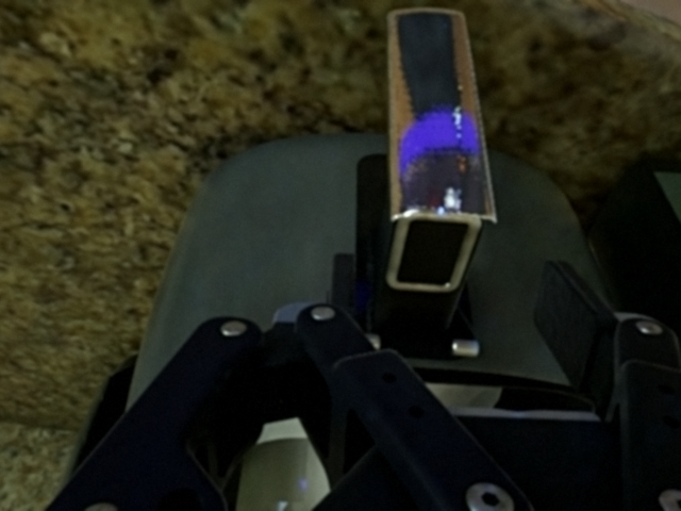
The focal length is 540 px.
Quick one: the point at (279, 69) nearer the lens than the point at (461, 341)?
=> no
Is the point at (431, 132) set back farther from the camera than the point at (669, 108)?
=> no
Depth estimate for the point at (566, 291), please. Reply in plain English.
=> Roughly 14.4 centimetres from the viewpoint.
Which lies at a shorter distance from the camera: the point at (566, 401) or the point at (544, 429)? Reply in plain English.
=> The point at (544, 429) sits closer.
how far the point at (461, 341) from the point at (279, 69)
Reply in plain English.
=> Straight line: 16.5 centimetres.
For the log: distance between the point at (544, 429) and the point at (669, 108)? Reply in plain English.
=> I get 26.8 centimetres.
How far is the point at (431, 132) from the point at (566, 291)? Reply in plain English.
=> It's about 7.3 centimetres.
